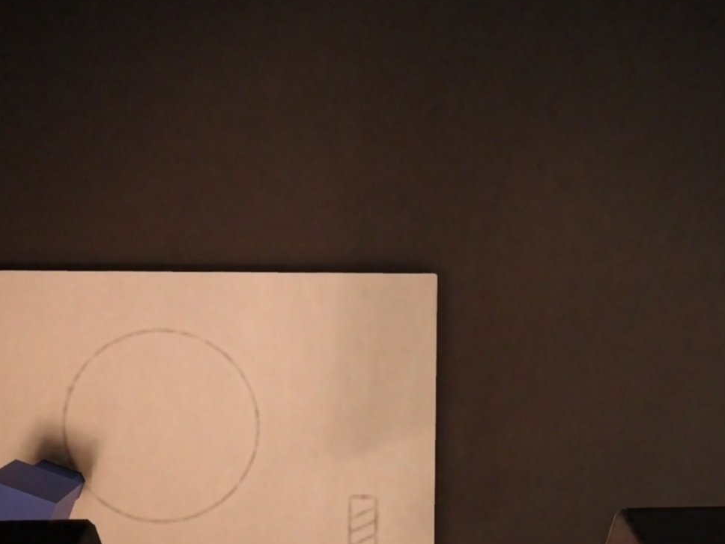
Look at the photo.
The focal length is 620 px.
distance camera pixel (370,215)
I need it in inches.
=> Roughly 8.1 in.
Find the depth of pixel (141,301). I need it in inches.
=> 7.9 in.
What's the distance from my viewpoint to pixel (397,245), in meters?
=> Depth: 0.206 m.
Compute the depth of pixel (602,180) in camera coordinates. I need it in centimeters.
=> It's roughly 20.5 cm from the lens.
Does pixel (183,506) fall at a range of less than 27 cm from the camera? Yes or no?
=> yes
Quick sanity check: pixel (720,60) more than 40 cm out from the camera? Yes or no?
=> no
